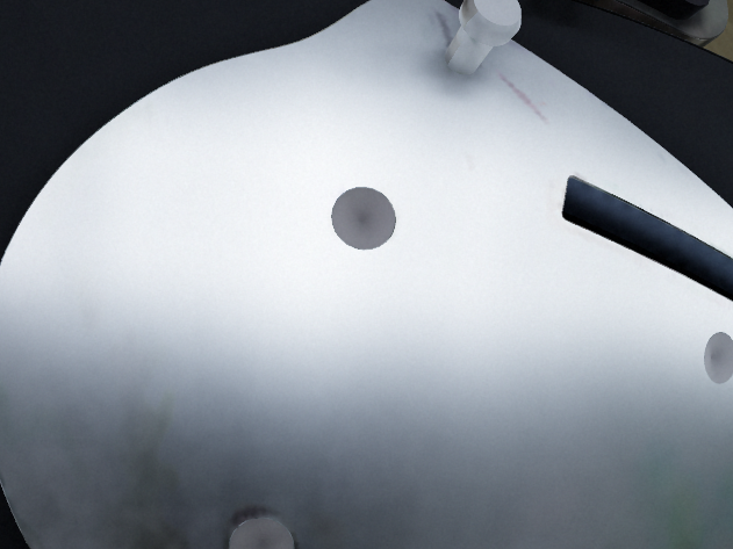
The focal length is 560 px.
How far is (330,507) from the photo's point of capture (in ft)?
0.344

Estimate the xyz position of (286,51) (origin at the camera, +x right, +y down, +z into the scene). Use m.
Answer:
(-0.016, -0.049, 0.116)

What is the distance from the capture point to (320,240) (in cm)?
11.2

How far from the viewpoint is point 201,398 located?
0.340ft

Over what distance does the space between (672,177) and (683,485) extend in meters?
0.077

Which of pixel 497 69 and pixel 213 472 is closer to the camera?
pixel 213 472

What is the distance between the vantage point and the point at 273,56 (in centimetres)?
11.6

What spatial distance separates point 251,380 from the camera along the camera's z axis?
10.6 centimetres

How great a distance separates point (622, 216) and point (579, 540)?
79mm

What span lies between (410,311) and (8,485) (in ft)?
0.302

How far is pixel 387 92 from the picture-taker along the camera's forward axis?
119mm

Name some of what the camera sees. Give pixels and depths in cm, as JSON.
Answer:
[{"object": "white metal plate", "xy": [318, 277], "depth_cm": 11.1}]

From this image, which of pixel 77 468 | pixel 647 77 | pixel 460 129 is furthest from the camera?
pixel 647 77

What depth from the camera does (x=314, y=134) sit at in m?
0.115

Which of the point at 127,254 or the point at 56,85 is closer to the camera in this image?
the point at 127,254

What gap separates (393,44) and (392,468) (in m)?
0.092

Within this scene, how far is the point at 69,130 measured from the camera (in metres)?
0.127

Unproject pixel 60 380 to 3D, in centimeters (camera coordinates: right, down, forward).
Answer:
(-6.1, 2.0, 9.9)
